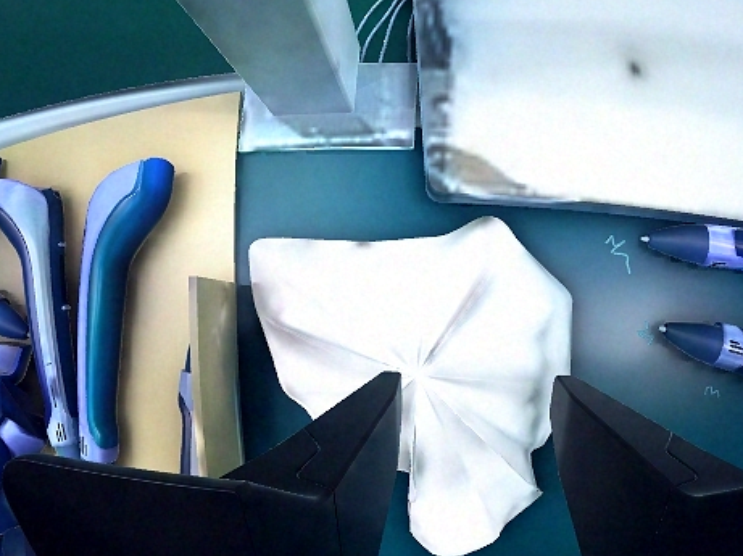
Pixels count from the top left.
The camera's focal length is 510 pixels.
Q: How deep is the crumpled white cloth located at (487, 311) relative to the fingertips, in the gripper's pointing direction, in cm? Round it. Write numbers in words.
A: Ten centimetres
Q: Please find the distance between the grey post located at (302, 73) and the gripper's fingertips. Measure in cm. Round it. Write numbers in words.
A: Fifteen centimetres
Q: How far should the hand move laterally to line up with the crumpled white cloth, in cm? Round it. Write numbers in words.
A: One centimetre to the right
